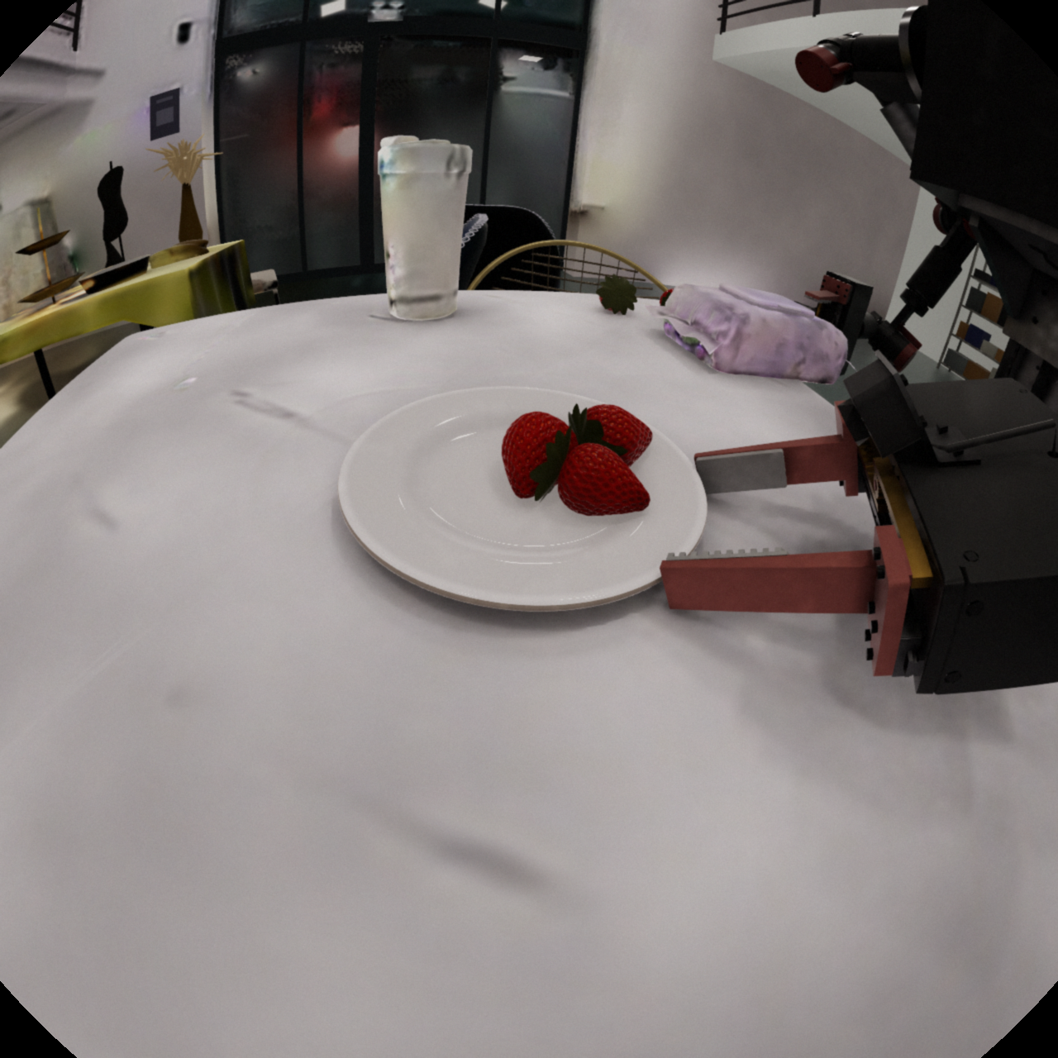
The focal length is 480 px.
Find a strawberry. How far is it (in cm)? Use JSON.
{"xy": [579, 481], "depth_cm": 17.8}
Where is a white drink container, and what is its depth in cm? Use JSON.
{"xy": [431, 222], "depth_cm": 33.4}
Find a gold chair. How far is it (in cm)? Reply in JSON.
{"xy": [500, 259], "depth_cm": 89.7}
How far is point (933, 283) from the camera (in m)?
0.478
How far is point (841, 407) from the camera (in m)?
0.133
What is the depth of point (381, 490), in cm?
18.2
